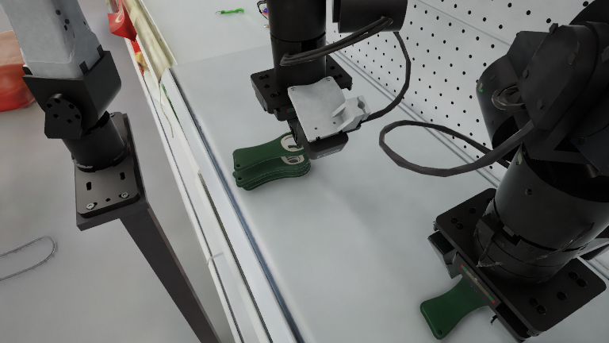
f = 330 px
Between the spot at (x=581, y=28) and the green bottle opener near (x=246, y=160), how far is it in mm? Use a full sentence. A string stretched from the green bottle opener near (x=246, y=160) to the spot at (x=581, y=28) would measure 343 millimeters.
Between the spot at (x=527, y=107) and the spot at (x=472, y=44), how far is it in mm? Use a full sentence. A string stretched from the spot at (x=472, y=44) to the spot at (x=527, y=107) would measure 350 millimeters.
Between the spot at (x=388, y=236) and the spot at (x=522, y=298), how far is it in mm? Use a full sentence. A string stretched from the spot at (x=522, y=298) to the spot at (x=388, y=236) would measure 181 millimeters.
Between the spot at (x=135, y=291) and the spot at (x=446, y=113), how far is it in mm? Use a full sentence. A string stretched from the spot at (x=446, y=113) to the spot at (x=135, y=291) would measure 1269 millimeters.
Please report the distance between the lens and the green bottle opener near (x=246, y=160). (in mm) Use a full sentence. Relative to the camera, the green bottle opener near (x=246, y=160) sits at a depth of 417 millimeters.
